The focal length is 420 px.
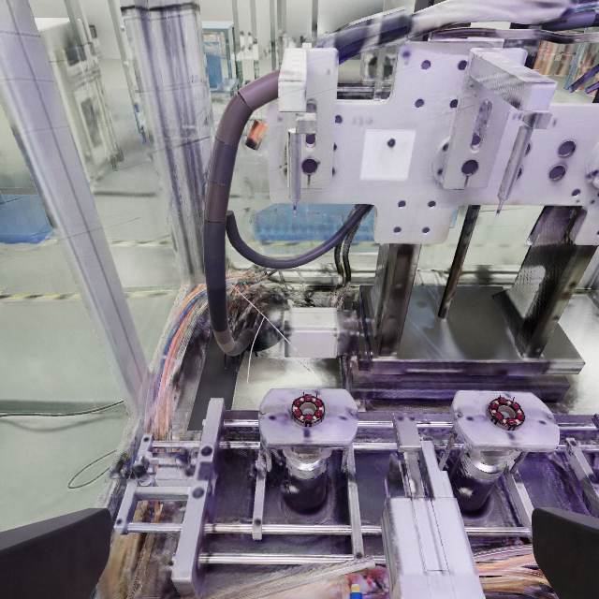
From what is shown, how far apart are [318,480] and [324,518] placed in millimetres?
63

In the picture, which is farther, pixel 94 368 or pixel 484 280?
pixel 94 368

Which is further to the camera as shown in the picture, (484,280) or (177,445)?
(484,280)

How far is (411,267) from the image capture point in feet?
1.754

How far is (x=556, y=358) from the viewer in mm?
686

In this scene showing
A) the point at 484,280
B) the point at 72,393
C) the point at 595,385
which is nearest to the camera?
the point at 595,385

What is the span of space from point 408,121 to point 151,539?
0.602 m

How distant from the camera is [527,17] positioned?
1.108 ft

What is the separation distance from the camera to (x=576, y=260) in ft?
1.723

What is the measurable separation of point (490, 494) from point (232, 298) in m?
0.535

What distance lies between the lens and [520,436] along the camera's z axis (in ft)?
1.052

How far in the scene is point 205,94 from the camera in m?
0.767

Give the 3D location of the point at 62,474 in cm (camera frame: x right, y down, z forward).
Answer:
(-79.8, 59.0, 141.4)

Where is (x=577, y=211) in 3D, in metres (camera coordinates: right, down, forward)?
(0.339, -0.107, 0.512)

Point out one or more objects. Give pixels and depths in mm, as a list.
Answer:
- wound stator coil (300, 405): 333 mm
- hose (238, 105): 384 mm

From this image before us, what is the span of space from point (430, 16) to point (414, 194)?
163mm

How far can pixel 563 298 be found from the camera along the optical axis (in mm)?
563

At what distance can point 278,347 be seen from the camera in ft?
2.836
